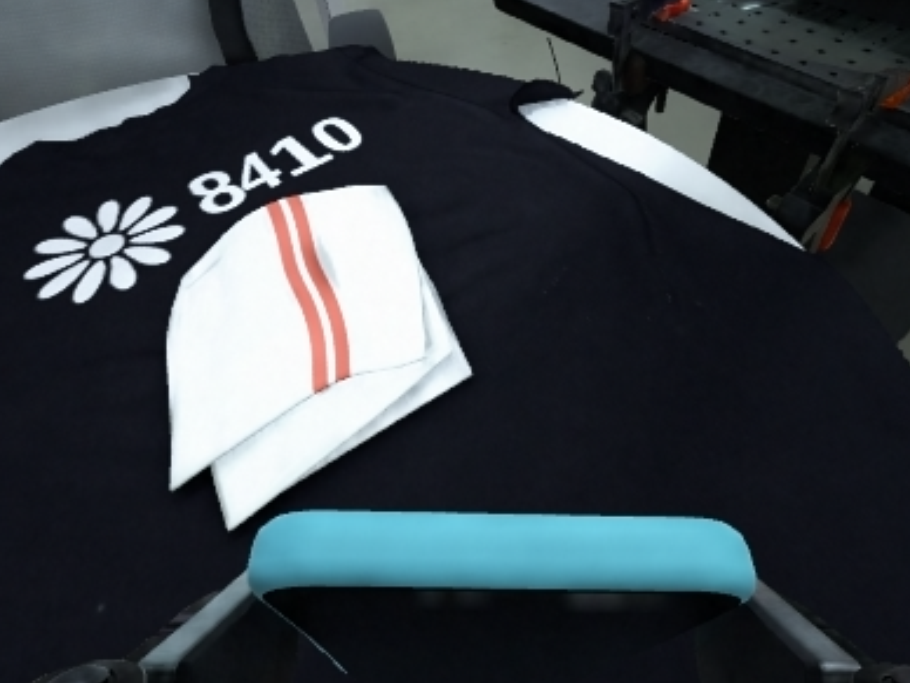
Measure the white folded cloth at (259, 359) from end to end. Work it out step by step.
Physical size ≈ 16.6 cm
Opposite edges: (171, 416), (417, 258)
Size in the image = √((417 - 171)² + (416 - 258)²) = 292 px
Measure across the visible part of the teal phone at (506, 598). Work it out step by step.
Physical size ≈ 6.5 cm
Opposite edges: (260, 598), (747, 598)
Size in the image = 747 - 260 = 487 px
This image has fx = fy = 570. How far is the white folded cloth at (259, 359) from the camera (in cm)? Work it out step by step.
Distance = focal length · physical size / size in the image = 570 · 16.6 / 292 = 32.4 cm
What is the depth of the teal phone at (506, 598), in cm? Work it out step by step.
Distance = focal length · physical size / size in the image = 570 · 6.5 / 487 = 7.6 cm
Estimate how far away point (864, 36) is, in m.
0.47
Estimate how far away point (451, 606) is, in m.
0.08
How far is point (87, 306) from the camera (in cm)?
38.6
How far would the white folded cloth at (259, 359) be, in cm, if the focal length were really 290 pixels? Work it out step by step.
Distance = focal length · physical size / size in the image = 290 · 16.6 / 292 = 16.5 cm
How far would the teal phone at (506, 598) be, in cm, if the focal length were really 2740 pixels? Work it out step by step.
Distance = focal length · physical size / size in the image = 2740 · 6.5 / 487 = 36.6 cm
